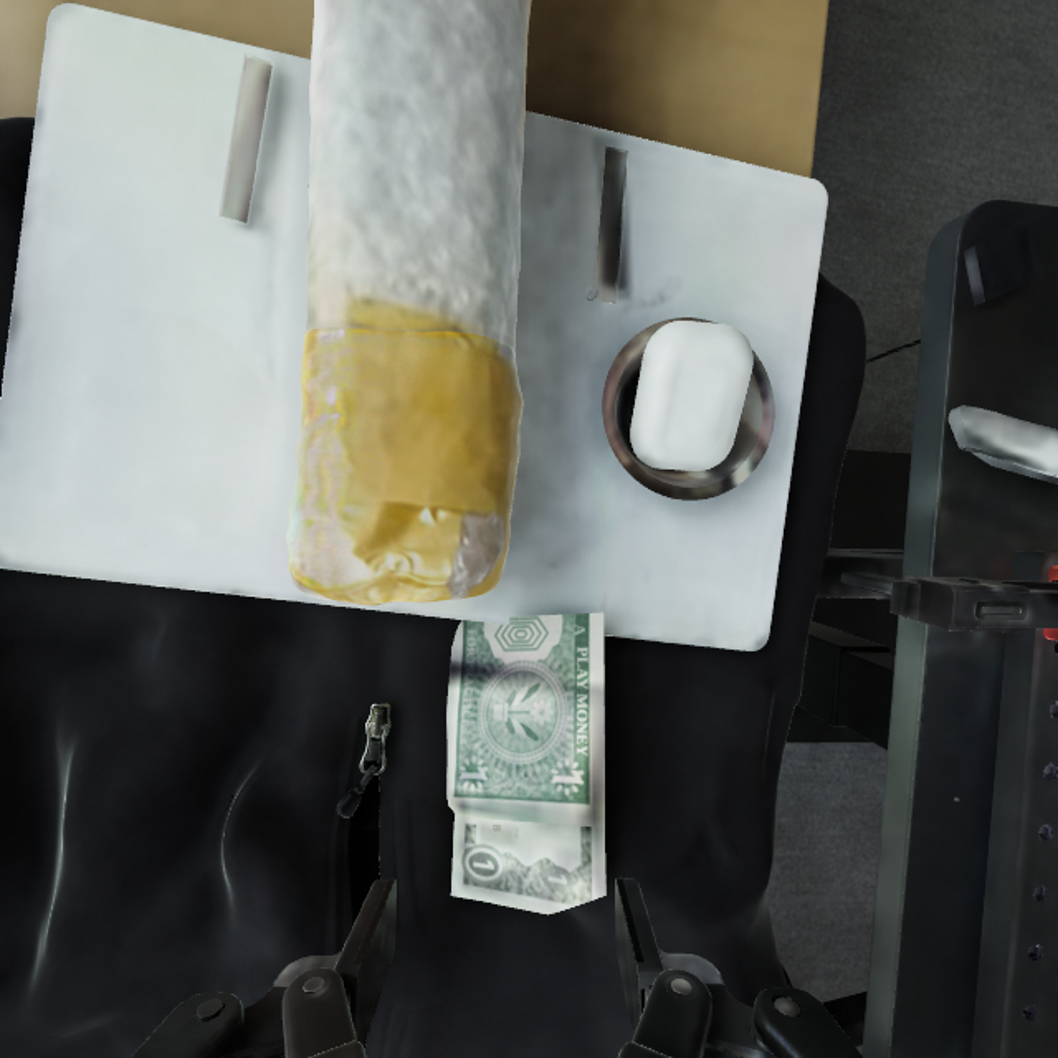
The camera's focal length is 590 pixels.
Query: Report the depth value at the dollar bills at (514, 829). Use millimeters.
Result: 237 millimeters
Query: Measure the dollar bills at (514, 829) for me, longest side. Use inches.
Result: 4.6 inches
